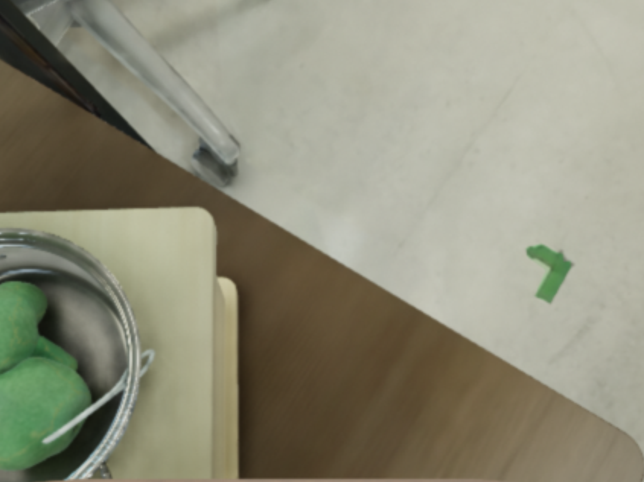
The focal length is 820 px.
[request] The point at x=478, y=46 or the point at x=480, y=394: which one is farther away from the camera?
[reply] the point at x=478, y=46
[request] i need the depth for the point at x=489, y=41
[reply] 4.3 ft
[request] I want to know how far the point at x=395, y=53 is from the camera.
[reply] 4.2 ft
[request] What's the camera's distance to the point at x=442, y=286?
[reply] 3.8 ft
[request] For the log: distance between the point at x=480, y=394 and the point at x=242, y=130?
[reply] 2.9 ft
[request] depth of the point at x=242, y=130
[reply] 4.1 ft
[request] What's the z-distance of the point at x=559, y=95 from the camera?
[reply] 4.2 ft
